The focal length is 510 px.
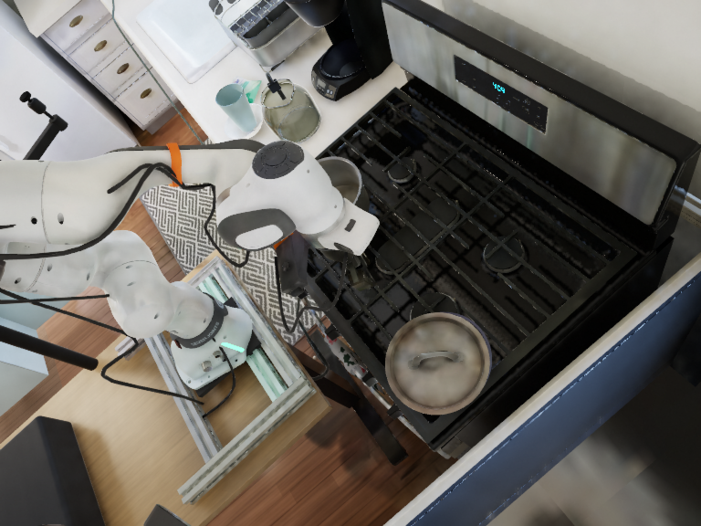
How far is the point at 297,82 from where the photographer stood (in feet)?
5.22

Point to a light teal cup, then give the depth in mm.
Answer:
(226, 97), 1512 mm

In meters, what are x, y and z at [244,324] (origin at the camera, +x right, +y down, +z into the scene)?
(-0.260, 0.150, 1.247)

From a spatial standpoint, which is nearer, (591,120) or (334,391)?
(591,120)

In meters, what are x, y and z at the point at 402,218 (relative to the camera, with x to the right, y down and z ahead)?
(0.119, -0.103, 1.183)

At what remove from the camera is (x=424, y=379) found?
3.040 feet

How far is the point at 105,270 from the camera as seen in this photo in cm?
96.5

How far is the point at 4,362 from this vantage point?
6.438 feet

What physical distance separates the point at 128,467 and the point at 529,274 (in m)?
1.07

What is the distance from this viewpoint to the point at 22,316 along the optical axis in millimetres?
2195

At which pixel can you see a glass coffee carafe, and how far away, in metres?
[283,102], 1.503 metres

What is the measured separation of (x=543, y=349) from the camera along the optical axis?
98.0cm

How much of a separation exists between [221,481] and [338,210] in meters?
0.76

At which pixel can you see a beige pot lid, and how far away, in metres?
[450,364], 0.923 metres

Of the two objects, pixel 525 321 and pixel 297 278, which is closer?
pixel 297 278

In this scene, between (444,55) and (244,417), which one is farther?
(244,417)

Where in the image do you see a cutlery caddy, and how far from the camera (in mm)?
[266, 26], 1508 mm

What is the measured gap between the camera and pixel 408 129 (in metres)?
1.38

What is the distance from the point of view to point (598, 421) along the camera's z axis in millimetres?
1550

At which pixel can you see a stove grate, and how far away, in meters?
[362, 349], 1.078 meters

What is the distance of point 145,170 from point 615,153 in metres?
0.75

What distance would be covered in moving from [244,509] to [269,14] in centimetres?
178.8
